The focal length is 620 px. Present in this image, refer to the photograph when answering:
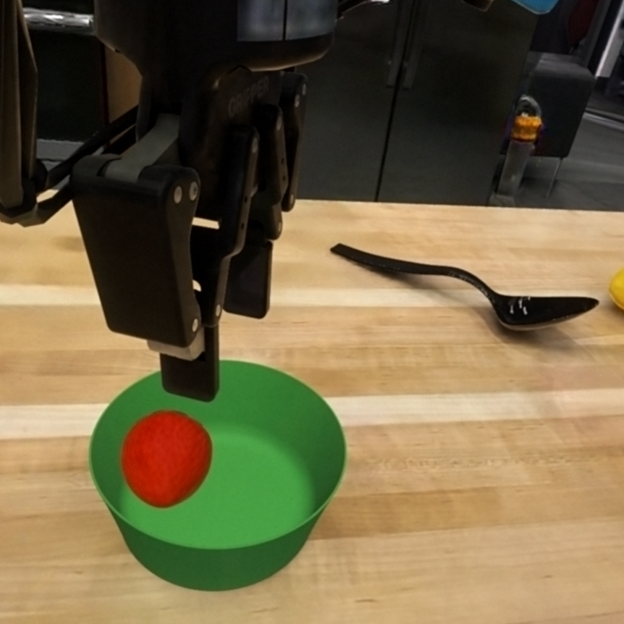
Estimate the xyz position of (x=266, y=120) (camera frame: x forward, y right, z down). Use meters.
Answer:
(0.219, -0.016, -0.067)

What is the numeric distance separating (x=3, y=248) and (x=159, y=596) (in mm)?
343

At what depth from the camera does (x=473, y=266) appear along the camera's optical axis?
57.5 cm

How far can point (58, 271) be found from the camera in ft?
1.600

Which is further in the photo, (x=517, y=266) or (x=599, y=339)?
(x=517, y=266)

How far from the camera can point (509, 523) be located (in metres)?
0.334

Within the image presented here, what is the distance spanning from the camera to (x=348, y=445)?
1.208ft

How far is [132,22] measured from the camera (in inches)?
6.67

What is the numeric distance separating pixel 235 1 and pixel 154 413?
203mm

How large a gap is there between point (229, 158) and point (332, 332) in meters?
0.270

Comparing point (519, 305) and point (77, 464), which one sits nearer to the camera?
point (77, 464)

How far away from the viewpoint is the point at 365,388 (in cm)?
41.3

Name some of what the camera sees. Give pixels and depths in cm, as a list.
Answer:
- black serving spoon (518,318): 50.2 cm
- red strawberry (164,475): 28.7 cm

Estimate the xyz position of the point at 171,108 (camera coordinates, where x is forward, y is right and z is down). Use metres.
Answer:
(0.180, -0.041, -0.059)

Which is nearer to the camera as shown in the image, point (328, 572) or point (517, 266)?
point (328, 572)

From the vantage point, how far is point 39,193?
0.114 meters

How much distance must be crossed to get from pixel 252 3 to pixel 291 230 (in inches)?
16.85

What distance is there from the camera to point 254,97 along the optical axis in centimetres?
21.4
